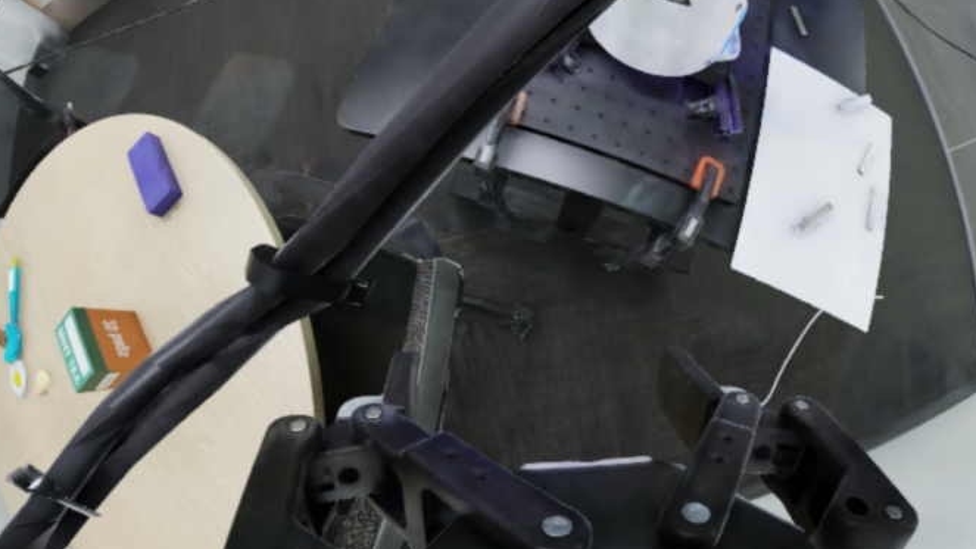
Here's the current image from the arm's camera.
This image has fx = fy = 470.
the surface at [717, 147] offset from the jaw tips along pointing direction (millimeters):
296
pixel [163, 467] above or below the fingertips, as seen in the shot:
below
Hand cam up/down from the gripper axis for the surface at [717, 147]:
up
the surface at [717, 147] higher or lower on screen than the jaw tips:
higher
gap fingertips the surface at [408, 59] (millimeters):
441
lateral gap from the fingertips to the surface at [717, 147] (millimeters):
right 239
